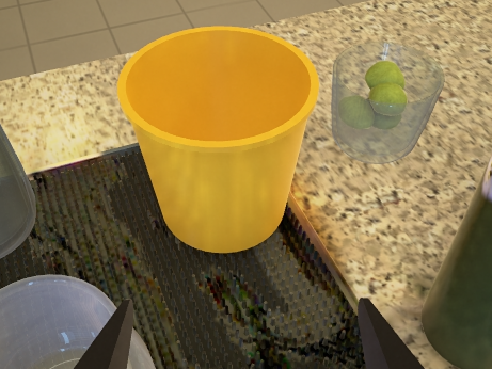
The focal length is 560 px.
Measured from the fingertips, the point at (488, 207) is 17.8cm away.
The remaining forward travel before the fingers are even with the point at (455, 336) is 12.8cm.
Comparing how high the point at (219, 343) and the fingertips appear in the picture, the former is lower.
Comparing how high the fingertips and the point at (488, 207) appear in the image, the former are lower.
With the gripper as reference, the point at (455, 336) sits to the right.
